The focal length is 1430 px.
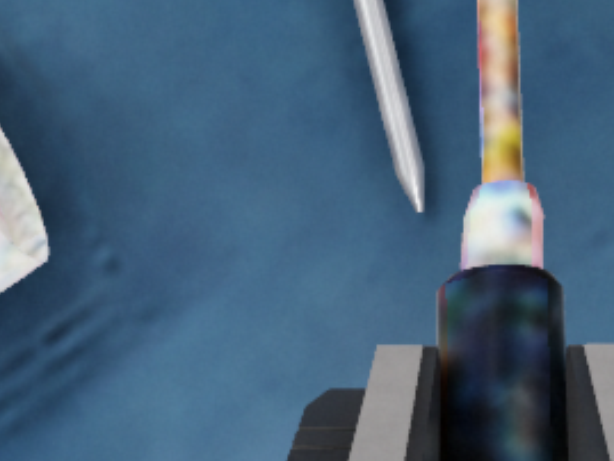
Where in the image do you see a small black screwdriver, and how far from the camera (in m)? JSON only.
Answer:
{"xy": [503, 425], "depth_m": 0.153}

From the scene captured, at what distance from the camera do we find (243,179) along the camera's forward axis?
253 mm

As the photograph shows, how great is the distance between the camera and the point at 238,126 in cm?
25.4

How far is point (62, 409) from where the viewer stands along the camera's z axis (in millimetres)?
257

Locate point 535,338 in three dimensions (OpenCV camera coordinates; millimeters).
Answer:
(25, 12, 156)

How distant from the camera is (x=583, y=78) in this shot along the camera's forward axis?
0.796 feet

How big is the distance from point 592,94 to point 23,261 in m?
0.098

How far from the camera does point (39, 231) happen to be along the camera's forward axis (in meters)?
0.252

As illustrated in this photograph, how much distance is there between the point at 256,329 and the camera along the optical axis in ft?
0.824

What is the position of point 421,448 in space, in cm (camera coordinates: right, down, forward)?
(1.0, 2.0, 13.0)

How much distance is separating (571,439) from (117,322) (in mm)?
122

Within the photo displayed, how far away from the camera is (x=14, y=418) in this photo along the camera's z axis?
0.849 feet

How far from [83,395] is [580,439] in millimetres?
136

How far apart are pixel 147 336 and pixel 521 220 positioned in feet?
0.354

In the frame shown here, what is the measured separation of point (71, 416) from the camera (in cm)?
25.7
